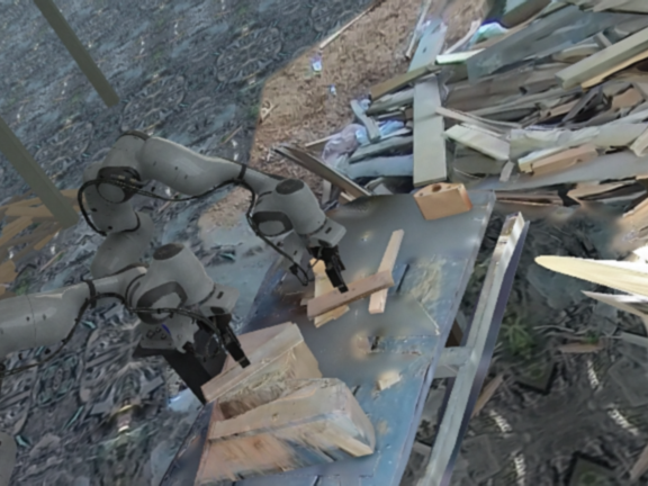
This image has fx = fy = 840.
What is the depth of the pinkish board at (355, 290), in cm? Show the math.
Actual size ≈ 25.3 cm
Opposite edges: (307, 311), (391, 276)
Size in the image = sqrt((391 - 307)^2 + (311 - 276)^2) = 91 px
Depth = focal length * actual size / size in the image = 840 * 25.3 / 91 = 233.5 cm
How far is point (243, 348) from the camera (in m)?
2.09
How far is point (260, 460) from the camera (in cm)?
193.1
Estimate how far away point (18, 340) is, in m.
1.66
